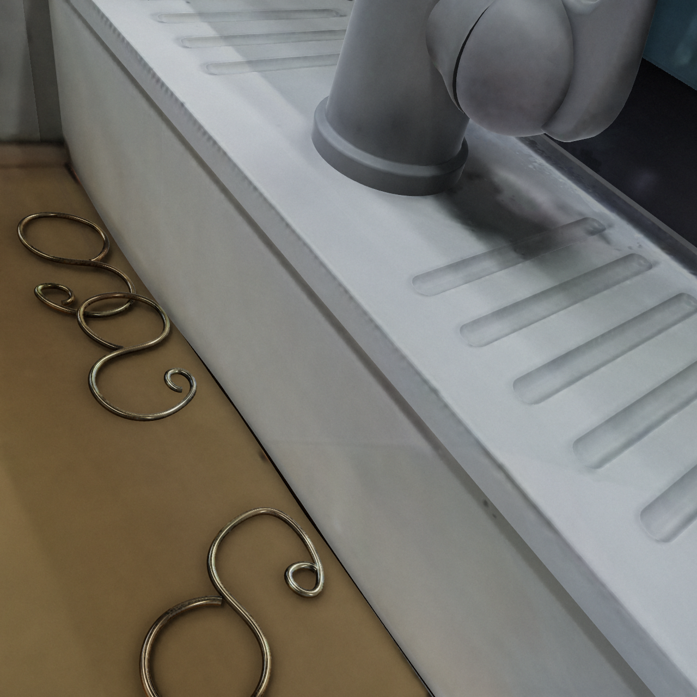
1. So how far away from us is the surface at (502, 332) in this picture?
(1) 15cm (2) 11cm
1
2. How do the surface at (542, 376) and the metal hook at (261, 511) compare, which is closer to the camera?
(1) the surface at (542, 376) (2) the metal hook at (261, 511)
1
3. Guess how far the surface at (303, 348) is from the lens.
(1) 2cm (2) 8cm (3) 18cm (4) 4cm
3
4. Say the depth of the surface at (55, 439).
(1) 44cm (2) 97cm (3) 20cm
3
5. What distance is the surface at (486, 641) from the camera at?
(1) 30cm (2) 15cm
2
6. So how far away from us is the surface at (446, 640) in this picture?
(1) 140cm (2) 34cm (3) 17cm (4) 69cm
3
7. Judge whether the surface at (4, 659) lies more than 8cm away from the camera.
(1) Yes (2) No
1
